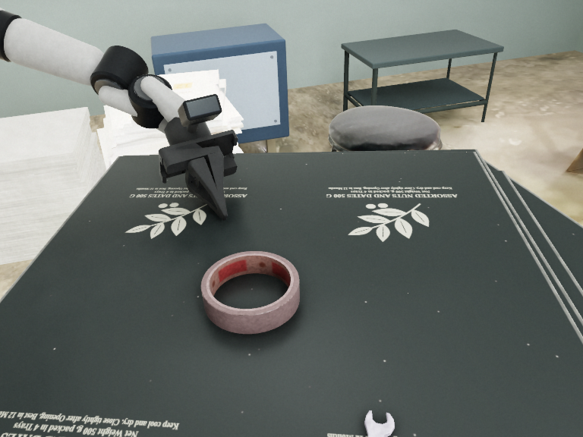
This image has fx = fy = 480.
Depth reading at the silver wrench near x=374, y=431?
35 cm.
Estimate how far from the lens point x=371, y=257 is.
53 cm.
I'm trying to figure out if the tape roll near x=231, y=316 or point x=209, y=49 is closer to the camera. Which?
The tape roll near x=231, y=316.
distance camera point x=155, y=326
45 cm.
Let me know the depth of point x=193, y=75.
210 cm.
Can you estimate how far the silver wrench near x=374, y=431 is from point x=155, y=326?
22 cm.
